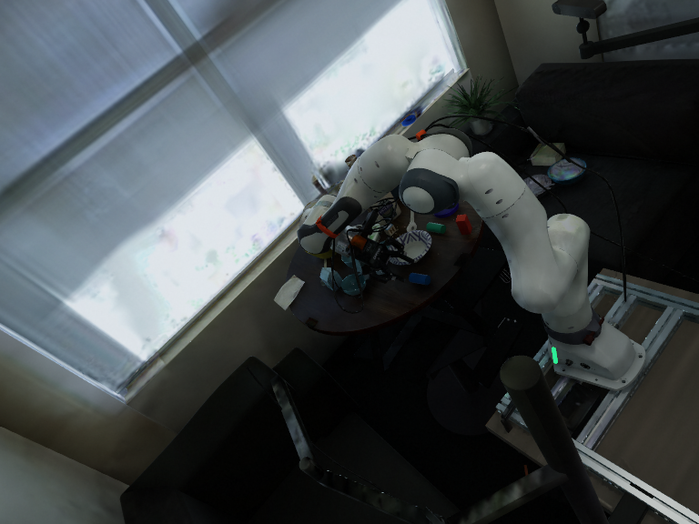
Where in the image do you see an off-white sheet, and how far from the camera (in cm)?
[295,285], 163.3 cm

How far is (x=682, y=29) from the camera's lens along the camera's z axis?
3.431 feet

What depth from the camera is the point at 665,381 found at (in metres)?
1.059

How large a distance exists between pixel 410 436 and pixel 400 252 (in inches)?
50.12

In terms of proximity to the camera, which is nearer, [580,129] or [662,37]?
[662,37]

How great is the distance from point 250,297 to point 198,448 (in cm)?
74.9

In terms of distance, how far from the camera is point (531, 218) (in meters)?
0.879

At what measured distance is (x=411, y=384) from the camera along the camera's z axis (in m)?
2.394

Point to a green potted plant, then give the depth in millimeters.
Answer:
(471, 107), 2417 millimeters

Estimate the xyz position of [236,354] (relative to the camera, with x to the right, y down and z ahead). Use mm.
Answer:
(-590, 481, 2296)

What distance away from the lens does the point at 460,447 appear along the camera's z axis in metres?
2.036

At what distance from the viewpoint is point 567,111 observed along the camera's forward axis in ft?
7.178

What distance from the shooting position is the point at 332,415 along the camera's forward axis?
6.629ft

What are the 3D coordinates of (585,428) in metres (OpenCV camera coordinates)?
(0.556, 0.393, 1.037)

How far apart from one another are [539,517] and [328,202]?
1.485m

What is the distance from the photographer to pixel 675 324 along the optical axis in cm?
110.4

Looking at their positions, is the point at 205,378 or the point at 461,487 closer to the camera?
the point at 461,487

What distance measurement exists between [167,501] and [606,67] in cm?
267.2

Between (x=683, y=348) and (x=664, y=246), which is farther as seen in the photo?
(x=664, y=246)
